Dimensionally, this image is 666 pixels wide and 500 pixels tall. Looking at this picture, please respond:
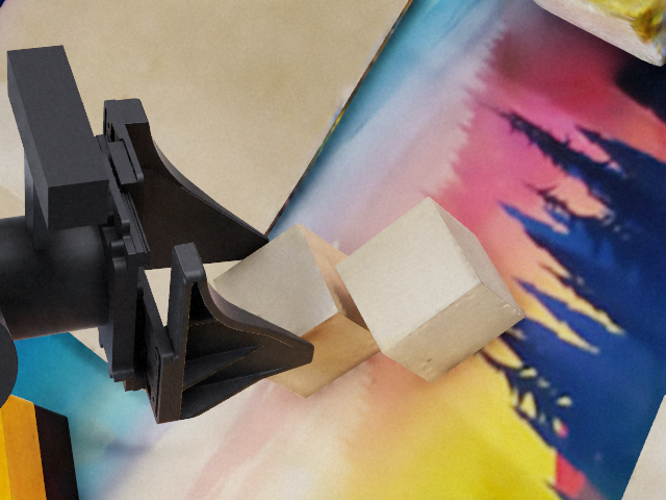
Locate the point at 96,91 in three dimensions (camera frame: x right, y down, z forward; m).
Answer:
(-0.148, -0.099, 0.990)

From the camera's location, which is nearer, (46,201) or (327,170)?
(46,201)

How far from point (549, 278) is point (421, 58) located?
16.0 centimetres

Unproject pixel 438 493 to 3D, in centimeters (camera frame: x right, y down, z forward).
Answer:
(5.3, 12.3, 79.8)

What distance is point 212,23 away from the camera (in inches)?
37.78

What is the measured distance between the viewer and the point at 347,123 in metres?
0.902

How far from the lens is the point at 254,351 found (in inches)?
29.79

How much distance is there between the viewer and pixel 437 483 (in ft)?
2.624

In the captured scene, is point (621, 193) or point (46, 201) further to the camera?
point (621, 193)

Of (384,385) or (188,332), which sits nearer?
(188,332)

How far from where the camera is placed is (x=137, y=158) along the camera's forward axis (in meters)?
0.762

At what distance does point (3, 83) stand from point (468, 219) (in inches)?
14.10

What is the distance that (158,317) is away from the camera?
72.8 cm

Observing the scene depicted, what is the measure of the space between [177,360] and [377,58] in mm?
267

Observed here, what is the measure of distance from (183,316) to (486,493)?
19.2 centimetres

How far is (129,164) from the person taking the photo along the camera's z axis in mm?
726

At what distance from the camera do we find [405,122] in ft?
2.896
